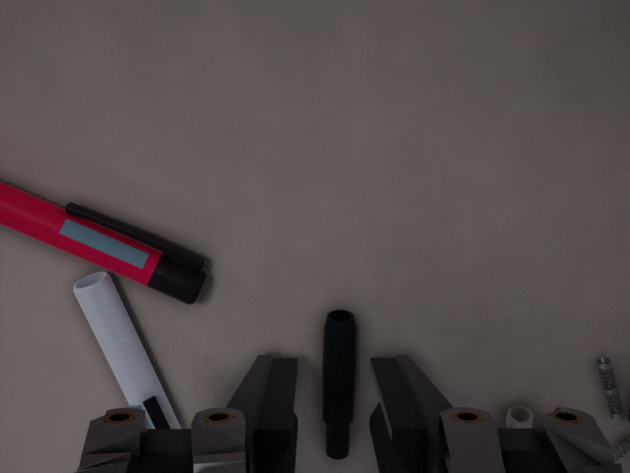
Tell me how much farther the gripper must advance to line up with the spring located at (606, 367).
10 mm.

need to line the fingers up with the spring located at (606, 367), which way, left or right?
Right.

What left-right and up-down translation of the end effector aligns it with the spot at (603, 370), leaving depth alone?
Right by 87 mm, up by 3 mm.

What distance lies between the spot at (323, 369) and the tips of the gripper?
9 mm.

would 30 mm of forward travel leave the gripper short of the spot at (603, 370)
Nope.

